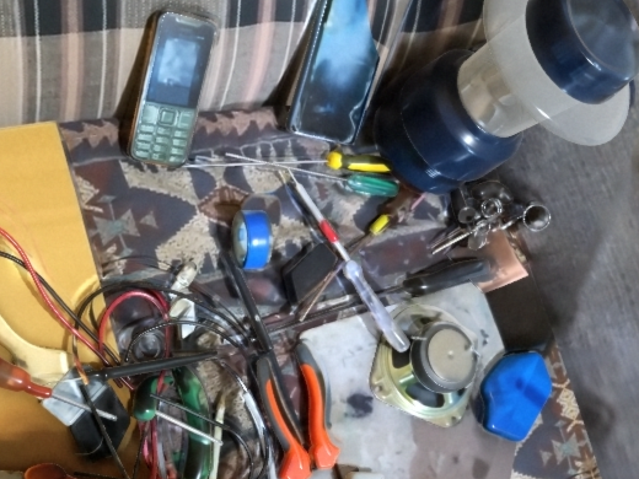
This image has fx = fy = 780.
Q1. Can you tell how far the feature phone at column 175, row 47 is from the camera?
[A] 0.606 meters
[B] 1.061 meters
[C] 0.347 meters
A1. A

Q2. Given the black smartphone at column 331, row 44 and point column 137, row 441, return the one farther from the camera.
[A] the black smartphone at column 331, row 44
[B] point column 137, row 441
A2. A

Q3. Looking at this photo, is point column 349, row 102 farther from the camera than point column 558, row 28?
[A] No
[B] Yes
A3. B

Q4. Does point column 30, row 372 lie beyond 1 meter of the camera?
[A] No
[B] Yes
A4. A

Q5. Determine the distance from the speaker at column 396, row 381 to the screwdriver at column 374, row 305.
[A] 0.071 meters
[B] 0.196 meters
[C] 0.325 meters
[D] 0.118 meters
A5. A

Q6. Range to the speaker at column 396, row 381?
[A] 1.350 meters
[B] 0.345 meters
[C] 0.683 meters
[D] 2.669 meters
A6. C

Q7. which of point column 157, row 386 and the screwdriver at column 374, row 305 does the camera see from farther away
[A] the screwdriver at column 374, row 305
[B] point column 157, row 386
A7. A

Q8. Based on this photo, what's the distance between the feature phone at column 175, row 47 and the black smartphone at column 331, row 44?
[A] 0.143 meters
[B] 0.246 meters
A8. A

